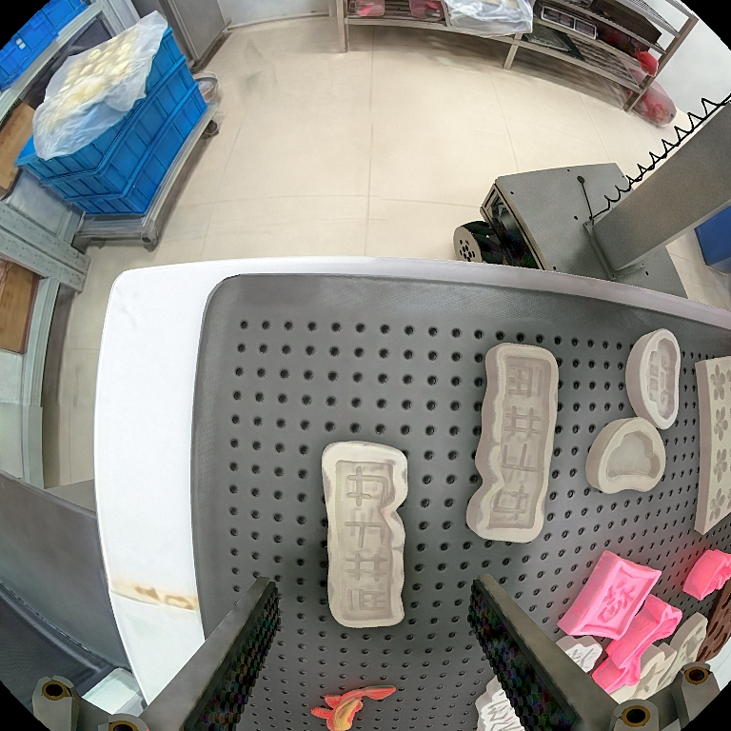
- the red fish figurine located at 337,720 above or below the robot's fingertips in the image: below
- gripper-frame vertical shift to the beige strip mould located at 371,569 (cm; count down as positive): 1.1
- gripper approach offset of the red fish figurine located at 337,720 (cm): 4.2
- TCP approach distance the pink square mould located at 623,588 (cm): 4.2
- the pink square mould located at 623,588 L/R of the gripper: right
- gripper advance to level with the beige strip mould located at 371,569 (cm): 4.6
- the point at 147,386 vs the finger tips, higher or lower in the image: higher
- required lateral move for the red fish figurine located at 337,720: left
